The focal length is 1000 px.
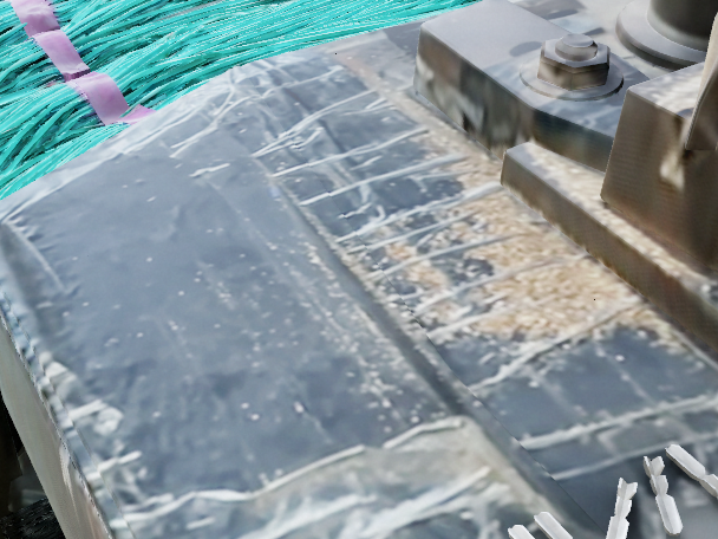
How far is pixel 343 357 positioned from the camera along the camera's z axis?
0.222 meters

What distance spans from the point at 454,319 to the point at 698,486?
0.063 meters

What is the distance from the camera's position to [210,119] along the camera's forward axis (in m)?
0.299

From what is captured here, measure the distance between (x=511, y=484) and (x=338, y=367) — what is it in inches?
1.78

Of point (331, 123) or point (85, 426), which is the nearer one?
point (85, 426)

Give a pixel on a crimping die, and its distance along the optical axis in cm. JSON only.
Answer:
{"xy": [710, 143], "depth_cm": 21.5}

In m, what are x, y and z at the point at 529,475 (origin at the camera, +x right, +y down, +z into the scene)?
(0.033, 0.040, 0.199)

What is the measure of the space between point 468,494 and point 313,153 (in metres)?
0.125

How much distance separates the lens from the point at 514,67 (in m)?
0.282

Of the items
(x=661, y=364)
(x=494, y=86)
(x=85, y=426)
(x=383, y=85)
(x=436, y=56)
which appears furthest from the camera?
(x=383, y=85)

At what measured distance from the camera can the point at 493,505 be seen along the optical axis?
193 mm

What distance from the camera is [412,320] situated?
0.232m

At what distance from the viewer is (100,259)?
244 millimetres

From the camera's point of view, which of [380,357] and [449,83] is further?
[449,83]

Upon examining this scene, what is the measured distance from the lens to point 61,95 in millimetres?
350

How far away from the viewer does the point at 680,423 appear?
0.698ft

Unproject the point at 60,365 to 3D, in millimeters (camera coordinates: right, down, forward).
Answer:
(-66, 21, 216)

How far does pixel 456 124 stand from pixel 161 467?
0.150 meters
